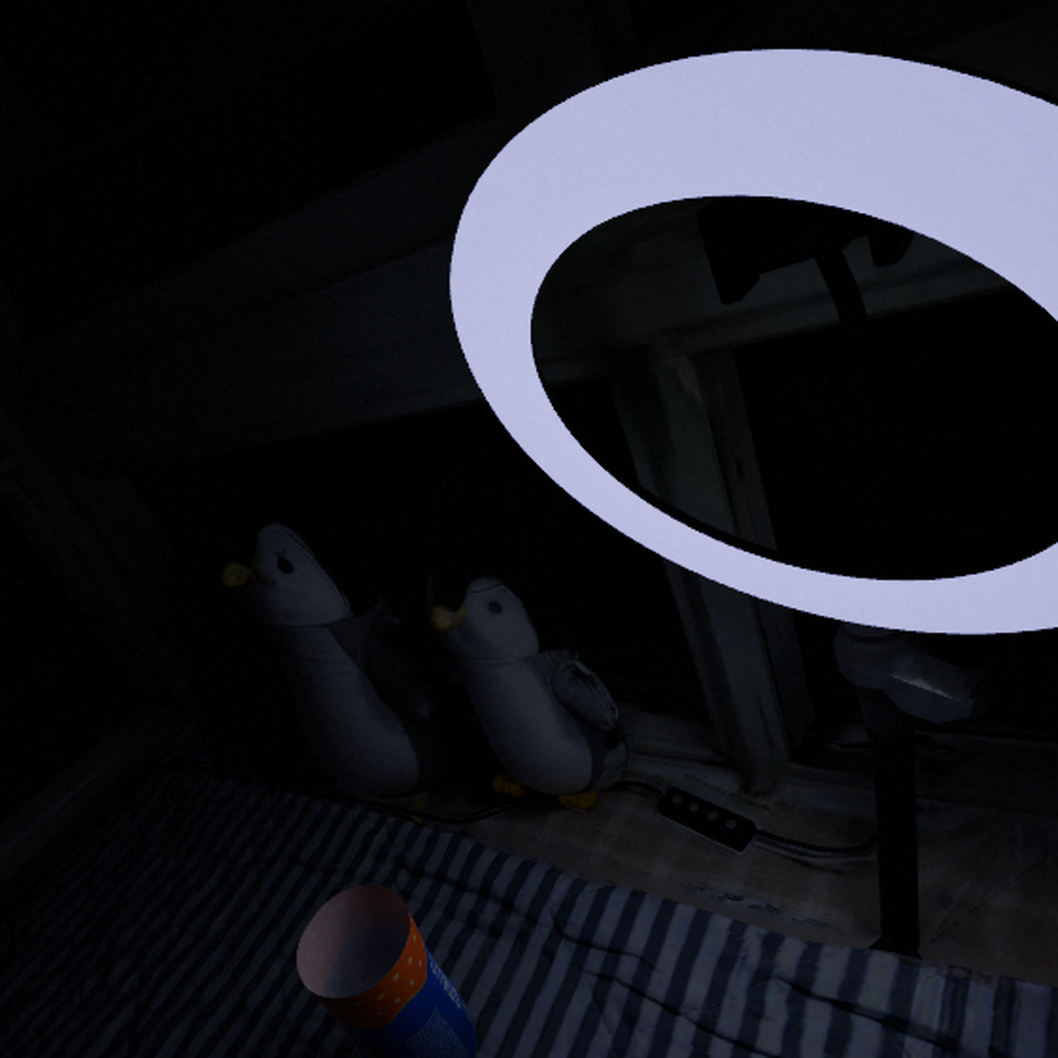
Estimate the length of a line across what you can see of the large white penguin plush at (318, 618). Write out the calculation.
Actual span ≈ 30.0 cm
Edge pixels: (241, 501), (434, 795)
Span in pixels = √((434 - 241)² + (795 - 501)²) = 352 px
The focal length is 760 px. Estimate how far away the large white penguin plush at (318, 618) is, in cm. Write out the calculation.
Depth = focal length × actual span / span in pixels = 760 × 30.0 / 352 = 64.8 cm
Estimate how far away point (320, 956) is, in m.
0.420
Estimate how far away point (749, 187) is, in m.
0.186
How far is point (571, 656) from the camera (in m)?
0.550
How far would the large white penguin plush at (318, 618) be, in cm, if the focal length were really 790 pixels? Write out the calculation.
Depth = focal length × actual span / span in pixels = 790 × 30.0 / 352 = 67.3 cm
